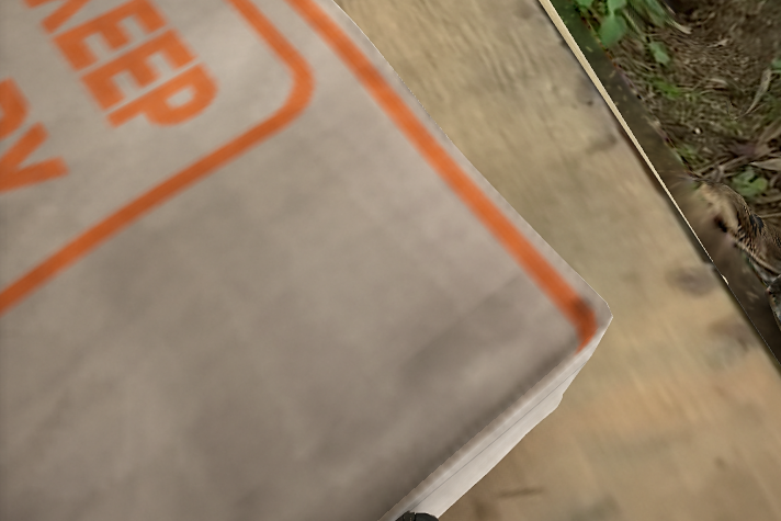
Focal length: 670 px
Q1. Relative move from jaws to the surface at [18, 326]? No need to be exact.
A1. Roughly 2 inches to the left, 1 inch up and 0 inches forward.

Q2. For this frame, decide whether the end effector is aligned with the surface at [495, 257] to within 0.88 inches.
A2. No.

